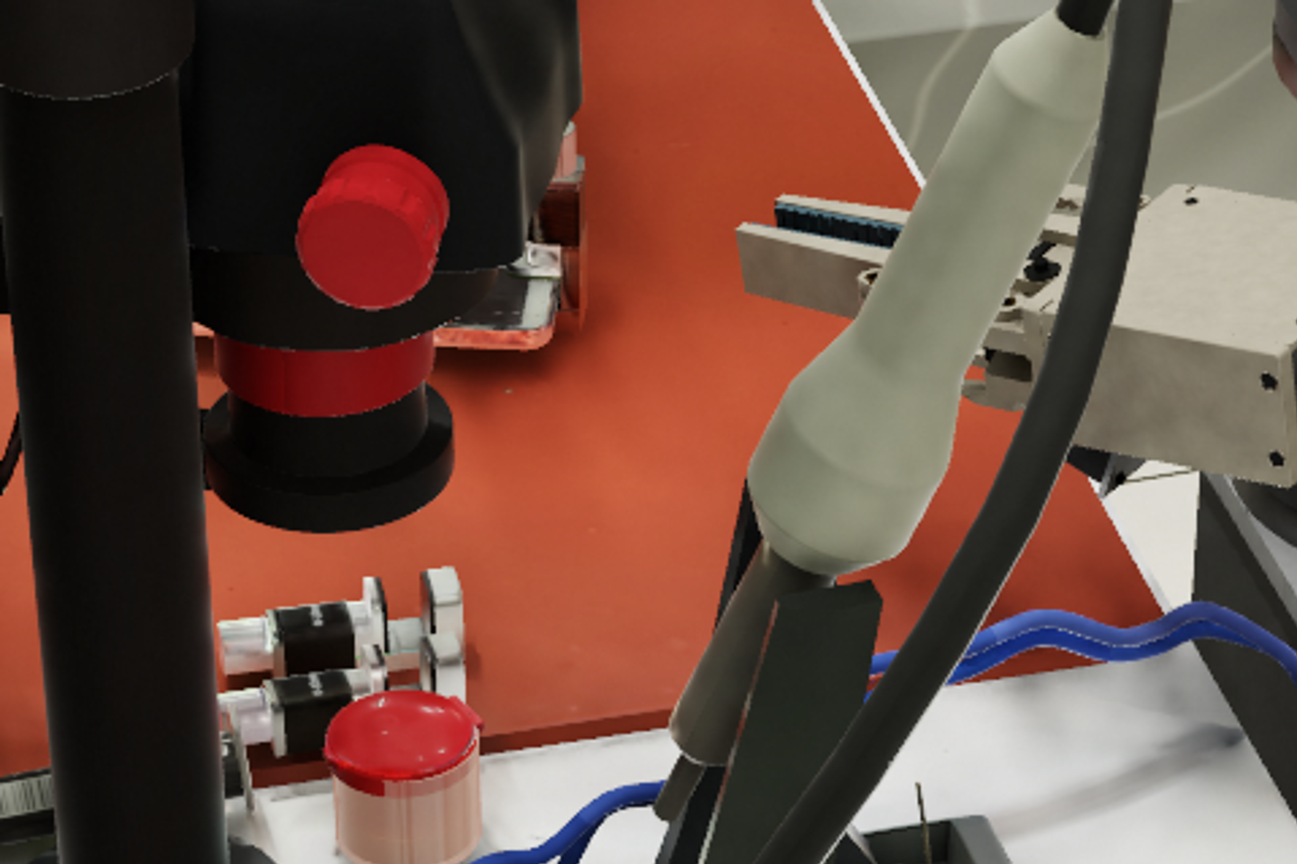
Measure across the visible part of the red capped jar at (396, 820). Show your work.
True span ≈ 4.1 cm
Opposite edges: (336, 837), (481, 798)
Span in pixels = sqrt((481 - 336)^2 + (837 - 798)^2) = 150 px
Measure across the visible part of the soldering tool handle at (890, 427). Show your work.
True span ≈ 4.3 cm
Opposite edges: (796, 376), (949, 459)
Span in pixels = sqrt((949 - 796)^2 + (459 - 376)^2) = 174 px
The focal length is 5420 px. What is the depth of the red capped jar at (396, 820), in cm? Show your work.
Distance from the camera = focal length * true span / span in pixels = 5420 * 4.1 / 150 = 148.1 cm
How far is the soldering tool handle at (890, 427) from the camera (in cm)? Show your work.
Distance from the camera = focal length * true span / span in pixels = 5420 * 4.3 / 174 = 133.9 cm
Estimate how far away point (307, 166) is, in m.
1.315
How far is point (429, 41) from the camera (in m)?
1.295
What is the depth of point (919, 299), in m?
1.300
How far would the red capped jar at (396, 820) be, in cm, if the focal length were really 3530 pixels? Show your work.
Distance from the camera = focal length * true span / span in pixels = 3530 * 4.1 / 150 = 96.5 cm
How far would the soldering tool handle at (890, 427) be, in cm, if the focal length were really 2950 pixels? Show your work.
Distance from the camera = focal length * true span / span in pixels = 2950 * 4.3 / 174 = 72.9 cm
